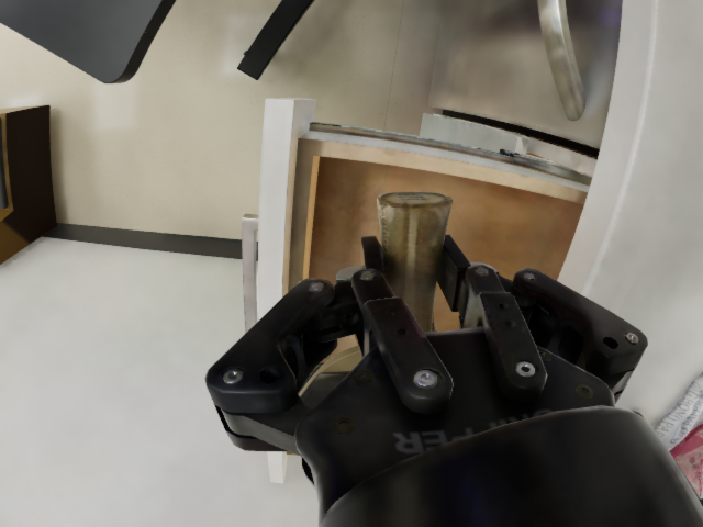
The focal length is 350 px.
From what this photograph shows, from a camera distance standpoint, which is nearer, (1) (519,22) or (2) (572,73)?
(2) (572,73)

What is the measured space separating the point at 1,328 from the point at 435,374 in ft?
3.281

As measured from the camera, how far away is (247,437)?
0.085 meters

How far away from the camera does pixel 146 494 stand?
1.173 ft

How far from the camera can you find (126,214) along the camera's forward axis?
42.09 inches

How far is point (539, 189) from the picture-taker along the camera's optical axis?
0.830 ft

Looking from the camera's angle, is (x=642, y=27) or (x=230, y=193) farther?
(x=230, y=193)

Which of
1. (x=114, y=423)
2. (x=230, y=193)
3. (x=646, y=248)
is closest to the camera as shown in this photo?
(x=646, y=248)

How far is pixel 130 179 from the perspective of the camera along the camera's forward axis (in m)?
1.011

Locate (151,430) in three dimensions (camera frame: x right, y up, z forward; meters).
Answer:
(-0.329, -0.275, 0.457)

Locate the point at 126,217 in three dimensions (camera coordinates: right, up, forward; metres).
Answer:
(-0.820, 0.166, 1.075)

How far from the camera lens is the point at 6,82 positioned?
770 millimetres

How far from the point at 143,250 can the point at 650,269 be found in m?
1.196

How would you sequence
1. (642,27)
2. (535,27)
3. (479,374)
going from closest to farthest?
(479,374), (642,27), (535,27)

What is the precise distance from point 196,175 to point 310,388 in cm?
101.7

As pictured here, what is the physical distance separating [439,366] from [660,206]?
0.786ft

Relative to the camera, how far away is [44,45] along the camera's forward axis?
6.91 inches

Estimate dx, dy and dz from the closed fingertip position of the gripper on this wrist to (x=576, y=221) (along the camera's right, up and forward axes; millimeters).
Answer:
(249, 47, 190)

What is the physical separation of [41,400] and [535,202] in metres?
0.855

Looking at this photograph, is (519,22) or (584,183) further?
(519,22)

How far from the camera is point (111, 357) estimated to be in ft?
1.882

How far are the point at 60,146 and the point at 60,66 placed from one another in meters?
0.308

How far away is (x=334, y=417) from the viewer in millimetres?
73

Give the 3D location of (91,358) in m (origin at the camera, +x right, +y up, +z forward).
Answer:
(-0.534, -0.195, 0.555)

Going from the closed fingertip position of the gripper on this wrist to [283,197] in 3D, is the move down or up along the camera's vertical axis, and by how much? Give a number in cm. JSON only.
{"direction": "up", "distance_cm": 3.8}

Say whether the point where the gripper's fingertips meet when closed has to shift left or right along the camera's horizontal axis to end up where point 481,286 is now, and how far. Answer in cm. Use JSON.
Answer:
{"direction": "right", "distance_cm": 1.9}

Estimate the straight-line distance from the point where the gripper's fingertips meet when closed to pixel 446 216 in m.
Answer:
0.036
